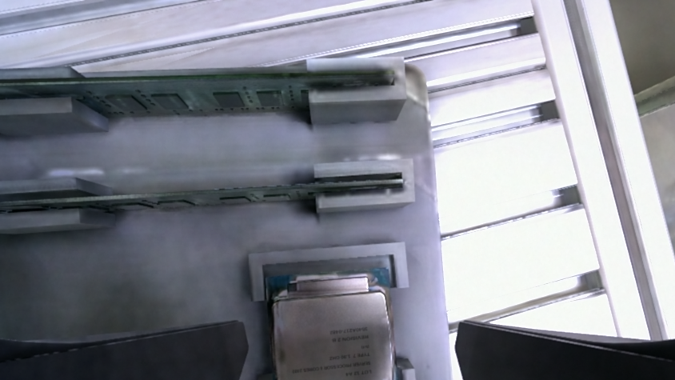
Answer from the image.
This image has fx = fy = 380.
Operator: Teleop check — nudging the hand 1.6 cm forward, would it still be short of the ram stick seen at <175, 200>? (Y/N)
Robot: Y
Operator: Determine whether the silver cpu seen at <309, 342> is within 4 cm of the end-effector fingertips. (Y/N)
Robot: Y
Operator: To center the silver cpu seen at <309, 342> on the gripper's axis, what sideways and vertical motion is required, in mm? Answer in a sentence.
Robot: Aligning the claw with the silver cpu seen at <309, 342> in the gripper's frame takes 15 mm to the left and 18 mm down.
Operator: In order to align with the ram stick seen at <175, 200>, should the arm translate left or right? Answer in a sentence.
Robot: In this image, the ram stick seen at <175, 200> sits on the gripper's left.
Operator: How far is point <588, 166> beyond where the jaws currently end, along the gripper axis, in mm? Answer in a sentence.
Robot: The forward distance from the fingertips along the tool axis to point <588, 166> is 80 mm.
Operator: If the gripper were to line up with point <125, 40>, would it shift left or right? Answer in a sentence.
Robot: In the photo, point <125, 40> is found to the left of the gripper.
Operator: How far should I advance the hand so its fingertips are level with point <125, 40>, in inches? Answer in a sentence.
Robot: The gripper's remaining advance to be level with point <125, 40> is 3.5 in.
